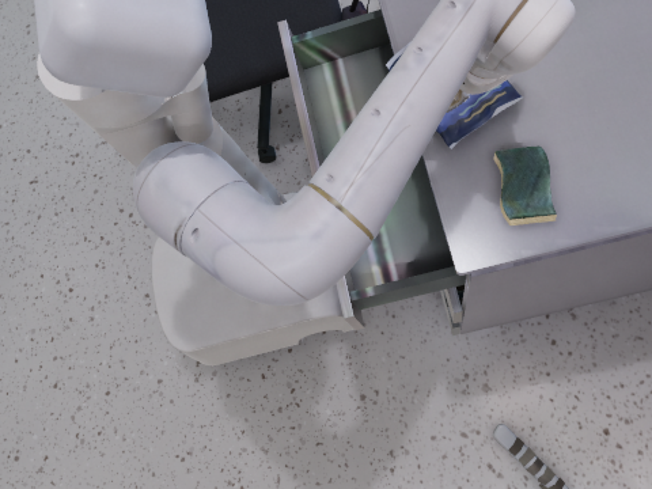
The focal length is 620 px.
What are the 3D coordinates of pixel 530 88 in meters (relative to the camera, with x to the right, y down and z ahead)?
(0.321, -0.244, 0.975)

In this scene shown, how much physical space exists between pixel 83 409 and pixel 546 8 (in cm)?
176.3

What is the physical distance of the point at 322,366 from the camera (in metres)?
1.782

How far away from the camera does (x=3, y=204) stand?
6.978ft

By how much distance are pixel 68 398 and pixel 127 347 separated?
24.2cm

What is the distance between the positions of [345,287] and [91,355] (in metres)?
1.180

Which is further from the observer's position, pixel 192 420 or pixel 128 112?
pixel 192 420

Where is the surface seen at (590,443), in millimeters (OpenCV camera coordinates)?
(681, 513, 1606)

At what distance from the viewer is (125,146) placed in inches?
31.44

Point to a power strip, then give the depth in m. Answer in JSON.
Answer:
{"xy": [529, 459], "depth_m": 1.590}

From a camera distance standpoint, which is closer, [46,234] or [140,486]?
[140,486]

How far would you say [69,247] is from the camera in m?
2.034

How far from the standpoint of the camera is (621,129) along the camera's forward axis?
0.932m

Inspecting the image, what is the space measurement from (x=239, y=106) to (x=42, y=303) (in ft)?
3.006

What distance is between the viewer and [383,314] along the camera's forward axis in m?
1.787

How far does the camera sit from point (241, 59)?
1.530 meters

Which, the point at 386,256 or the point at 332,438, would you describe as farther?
the point at 332,438

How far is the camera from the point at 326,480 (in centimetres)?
170.1
